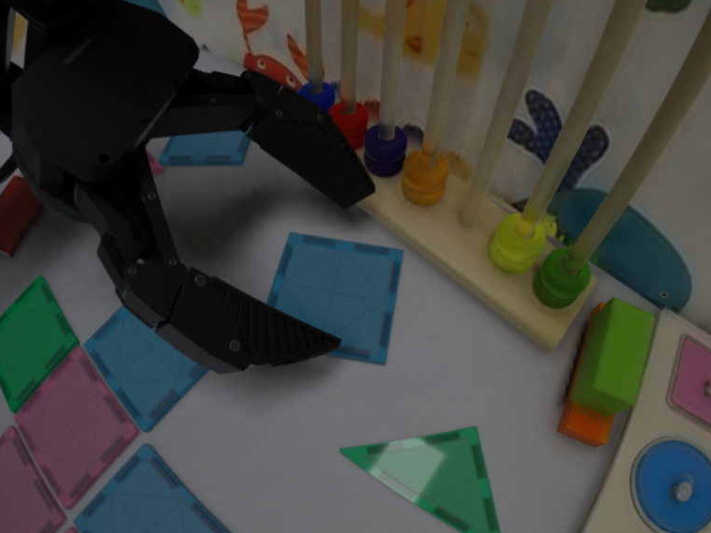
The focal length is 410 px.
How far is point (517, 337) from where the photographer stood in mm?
231

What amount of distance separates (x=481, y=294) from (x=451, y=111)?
124 mm

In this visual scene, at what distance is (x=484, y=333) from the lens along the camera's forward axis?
23.3 cm

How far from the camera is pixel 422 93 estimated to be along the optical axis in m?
0.261

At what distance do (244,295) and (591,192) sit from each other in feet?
0.687

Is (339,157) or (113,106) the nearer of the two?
(113,106)

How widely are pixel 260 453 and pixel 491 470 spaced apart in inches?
4.84

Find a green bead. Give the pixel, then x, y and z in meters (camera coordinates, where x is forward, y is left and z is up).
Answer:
[555,273], at (0.207, -0.109, -0.004)

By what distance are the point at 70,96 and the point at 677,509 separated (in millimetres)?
355

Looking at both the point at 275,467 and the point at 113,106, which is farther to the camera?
the point at 275,467

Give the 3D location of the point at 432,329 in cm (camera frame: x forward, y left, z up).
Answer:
(23.6, -4.5, -3.7)

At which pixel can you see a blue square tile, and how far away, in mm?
(129,529), 170 mm

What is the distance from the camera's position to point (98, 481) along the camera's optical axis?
18.7 centimetres

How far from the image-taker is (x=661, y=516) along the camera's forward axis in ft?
0.520

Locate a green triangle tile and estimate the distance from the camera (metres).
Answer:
(428, 475), 0.188 metres

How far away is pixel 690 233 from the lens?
0.186 metres

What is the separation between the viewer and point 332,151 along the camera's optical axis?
217 millimetres

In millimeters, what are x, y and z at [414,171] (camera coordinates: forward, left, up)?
(246, -35, 58)

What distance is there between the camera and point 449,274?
25.1 centimetres

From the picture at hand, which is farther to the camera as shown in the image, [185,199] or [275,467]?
[185,199]
